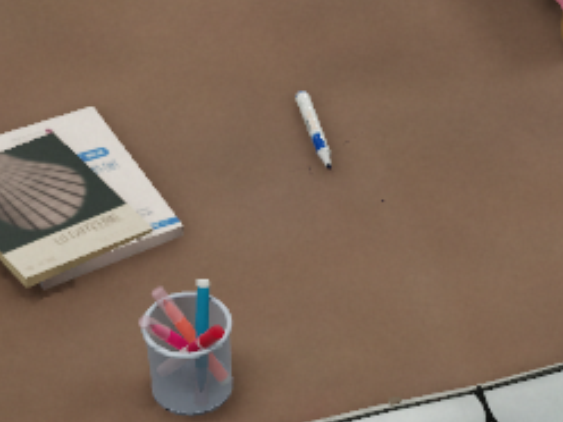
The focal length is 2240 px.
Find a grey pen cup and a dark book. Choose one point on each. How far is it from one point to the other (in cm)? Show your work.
Grey pen cup: at (203, 373), depth ~ 228.1 cm
Dark book: at (44, 178), depth ~ 253.4 cm
Difference across the image ~ 29.1 cm
Depth difference = 253.4 - 228.1 = 25.3 cm
Distance = sqrt(difference across the image**2 + depth difference**2) = sqrt(29.1**2 + 25.3**2) = 38.6 cm
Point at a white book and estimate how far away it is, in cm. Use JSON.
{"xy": [87, 121], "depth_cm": 263.2}
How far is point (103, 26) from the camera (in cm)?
279.0
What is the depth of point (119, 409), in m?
2.318
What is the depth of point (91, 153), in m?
2.589
